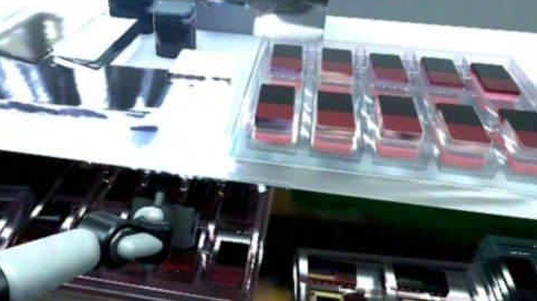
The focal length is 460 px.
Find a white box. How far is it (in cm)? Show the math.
Location: (214, 71)
Edge pixels: (171, 66), (238, 72)
Apparent span = √((238 - 171)² + (72 - 66)²) = 67 px
Actual span ≈ 11.2 cm
Distance from the camera = focal length × actual span / apparent span = 460 × 11.2 / 67 = 76.9 cm
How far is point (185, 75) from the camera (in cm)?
69.8
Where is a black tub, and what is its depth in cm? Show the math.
Location: (174, 28)
Edge pixels: (154, 29), (195, 28)
Apparent span = √((195 - 154)² + (29 - 28)²) = 41 px
Actual span ≈ 7.8 cm
Distance from the camera = focal length × actual span / apparent span = 460 × 7.8 / 41 = 87.5 cm
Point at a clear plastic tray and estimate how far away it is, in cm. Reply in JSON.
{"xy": [430, 94], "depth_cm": 68.0}
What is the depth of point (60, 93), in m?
0.673
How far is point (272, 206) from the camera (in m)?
1.129
